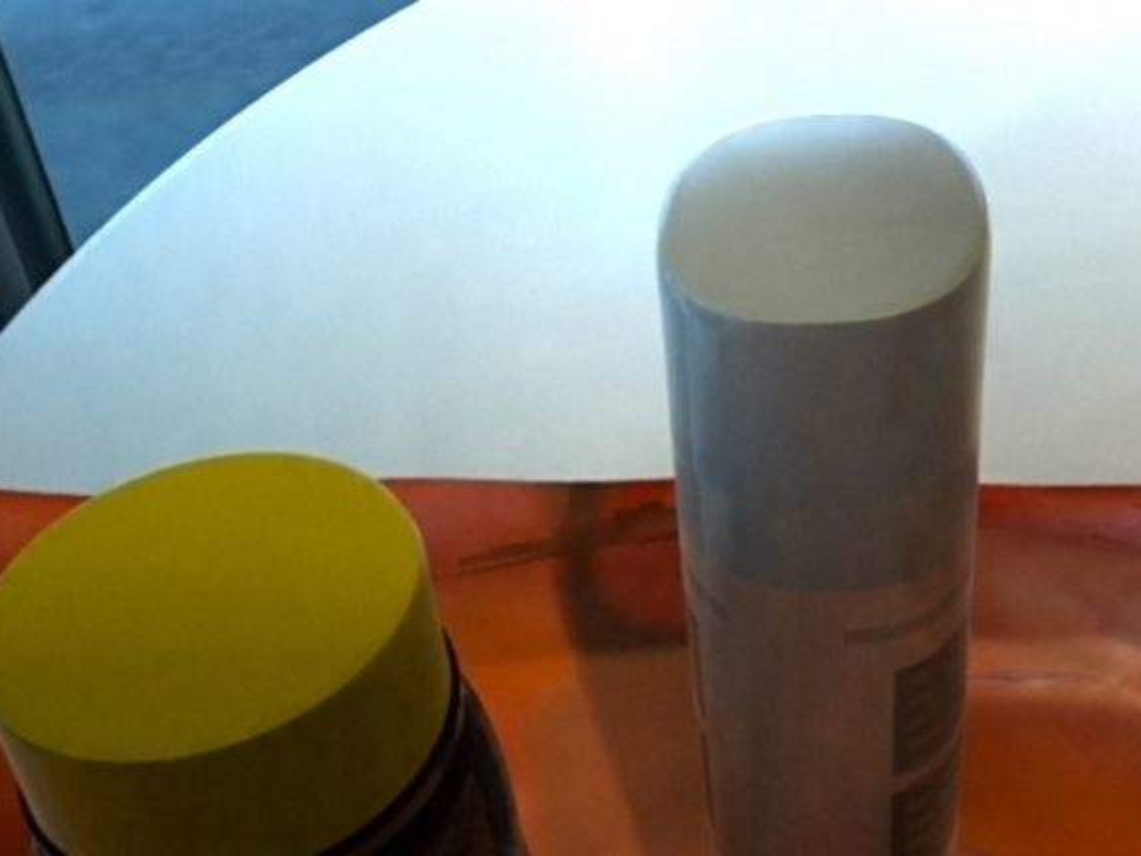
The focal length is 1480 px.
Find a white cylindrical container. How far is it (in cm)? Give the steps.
Pixel: (876, 631)
Opposite edges: (689, 646), (968, 642)
Span in the image = sqrt((968 - 689)^2 + (646 - 642)^2) = 279 px
True span: about 2.9 cm
Depth = focal length * true span / span in the image = 1480 * 2.9 / 279 = 15.4 cm
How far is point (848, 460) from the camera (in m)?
0.136
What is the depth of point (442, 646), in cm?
13.0
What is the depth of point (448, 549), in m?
0.214
